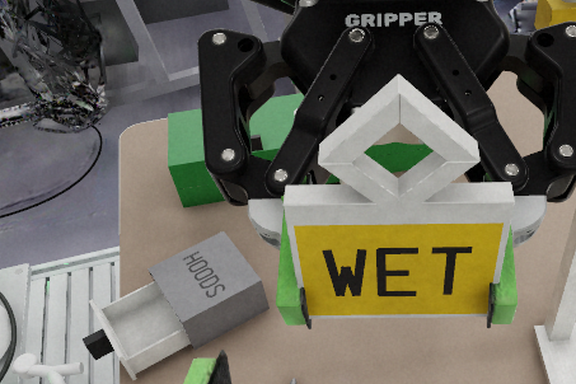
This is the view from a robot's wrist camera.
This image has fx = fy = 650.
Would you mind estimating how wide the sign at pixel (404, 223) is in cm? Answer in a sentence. The sign at pixel (404, 223) is roughly 6.2 cm across.
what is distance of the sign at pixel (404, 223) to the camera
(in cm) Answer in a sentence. Relative to the camera, the sign at pixel (404, 223) sits at a depth of 17.9 cm.
